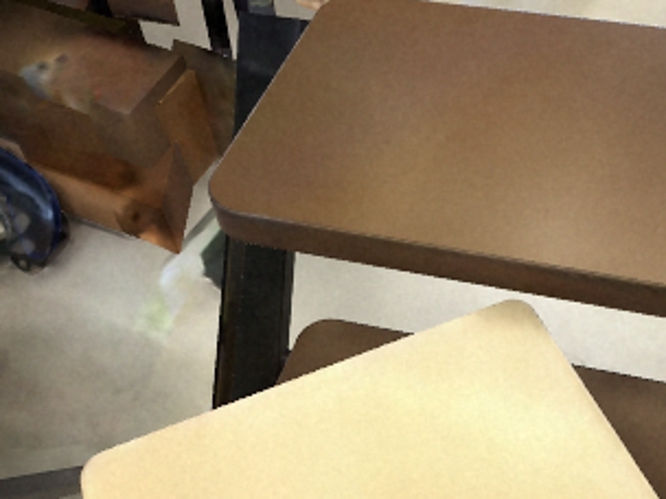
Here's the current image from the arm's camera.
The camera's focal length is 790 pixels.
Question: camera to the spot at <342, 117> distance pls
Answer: 31.1 centimeters.

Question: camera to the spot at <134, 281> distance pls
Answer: 141.5 centimeters.

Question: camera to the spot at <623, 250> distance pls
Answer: 24.7 centimeters.

